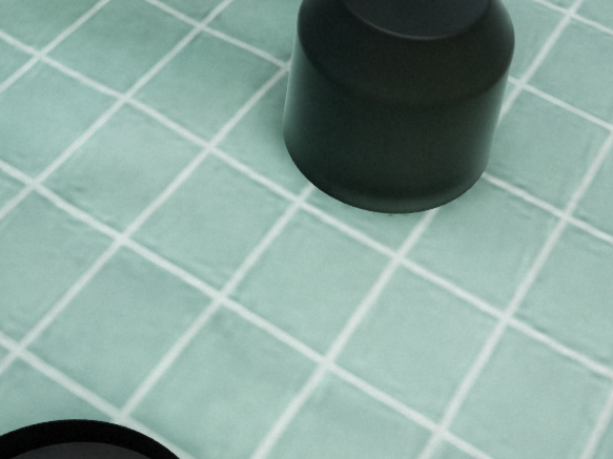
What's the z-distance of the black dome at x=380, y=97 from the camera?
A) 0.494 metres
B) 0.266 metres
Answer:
B) 0.266 metres
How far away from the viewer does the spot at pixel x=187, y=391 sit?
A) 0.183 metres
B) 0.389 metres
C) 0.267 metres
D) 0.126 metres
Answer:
C) 0.267 metres
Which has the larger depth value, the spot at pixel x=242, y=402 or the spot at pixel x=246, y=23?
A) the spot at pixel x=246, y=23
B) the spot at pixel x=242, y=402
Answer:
A) the spot at pixel x=246, y=23
